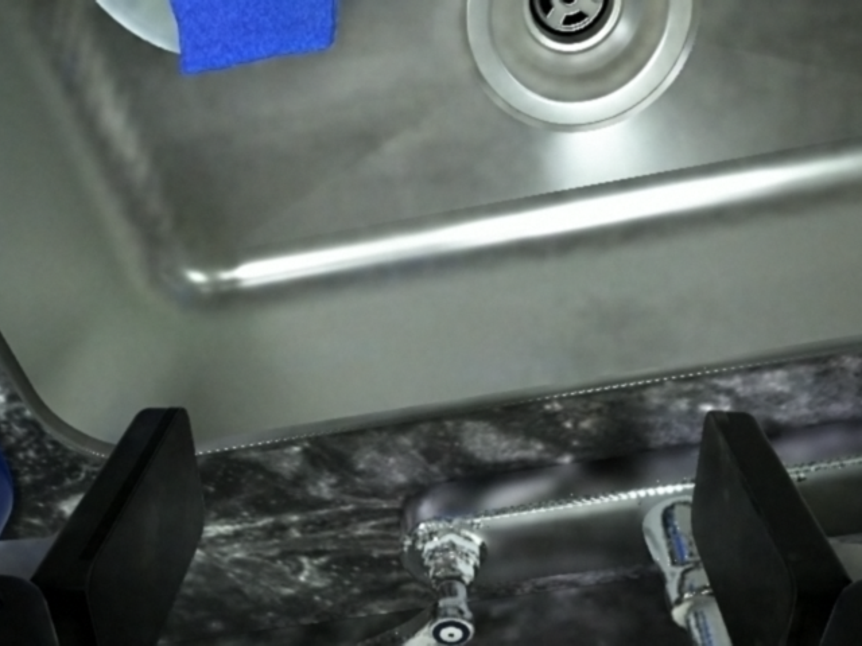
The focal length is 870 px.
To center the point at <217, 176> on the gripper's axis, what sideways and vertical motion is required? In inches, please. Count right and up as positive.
-5.1, -2.1

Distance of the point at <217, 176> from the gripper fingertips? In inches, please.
14.6

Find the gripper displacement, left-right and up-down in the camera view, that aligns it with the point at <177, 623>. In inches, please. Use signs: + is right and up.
-5.8, -10.2

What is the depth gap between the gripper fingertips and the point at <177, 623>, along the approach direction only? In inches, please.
9.1

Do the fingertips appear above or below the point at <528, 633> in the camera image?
above

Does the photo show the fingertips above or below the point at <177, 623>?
above

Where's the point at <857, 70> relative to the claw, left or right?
right

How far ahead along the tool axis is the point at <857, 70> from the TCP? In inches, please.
13.4

